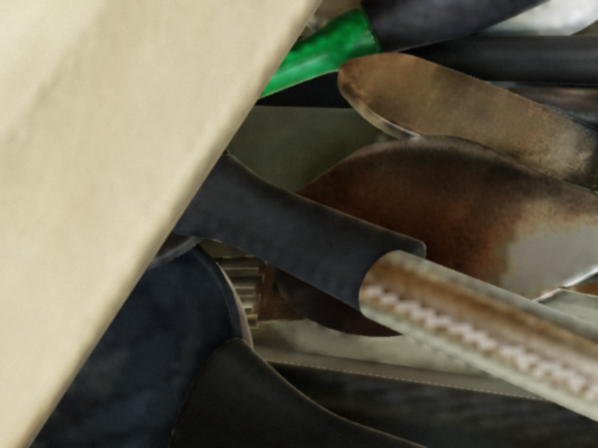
Q1. Is the surface at (180, 283) or is the long thin utensil @ (412, 286) the farther one from the camera?
A1. the surface at (180, 283)

Q2. what depth is the surface at (267, 228) at
A2. approximately 31 cm

Q3. Say the depth of the surface at (456, 64).
A3. approximately 39 cm

Q4. Range to the surface at (71, 61)?
A4. approximately 13 cm

Q5. Between the long thin utensil @ (412, 286) and the surface at (578, 154), how far is it?
A5. approximately 9 cm

Q6. Range to the surface at (488, 368)?
A6. approximately 27 cm

Q7. Is the separation between the surface at (578, 154) and the camera under 50 cm?
A7. yes

Q8. From the viewpoint of this shot, is the surface at (261, 77) under 40 cm away?
A8. yes

